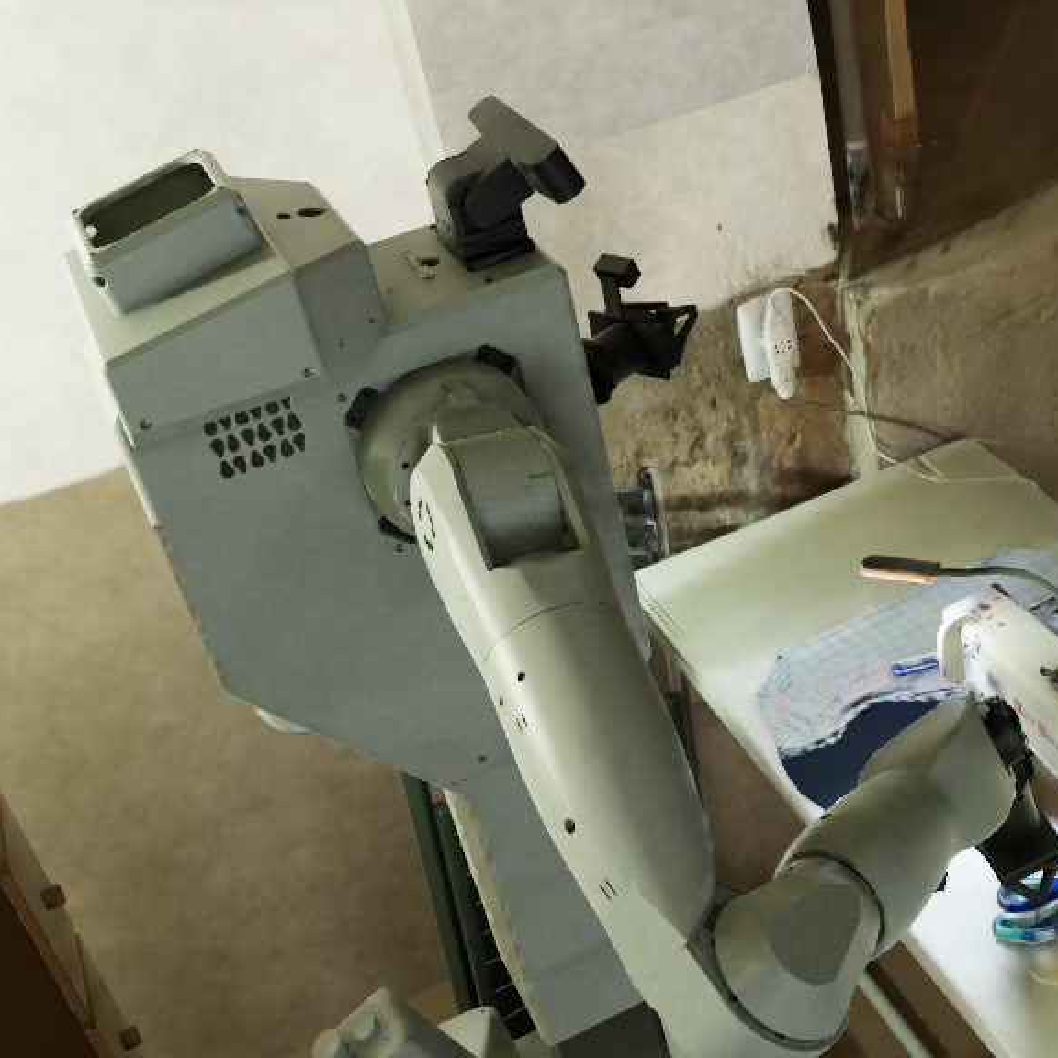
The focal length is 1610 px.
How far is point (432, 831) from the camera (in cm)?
216.2
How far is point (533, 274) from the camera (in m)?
1.335
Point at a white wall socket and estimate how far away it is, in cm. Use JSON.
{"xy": [752, 309], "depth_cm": 214.0}
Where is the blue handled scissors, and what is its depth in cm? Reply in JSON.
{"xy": [1024, 913], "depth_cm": 156.8}
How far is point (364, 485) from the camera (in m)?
1.354
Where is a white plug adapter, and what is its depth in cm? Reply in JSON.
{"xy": [776, 348], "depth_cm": 214.6}
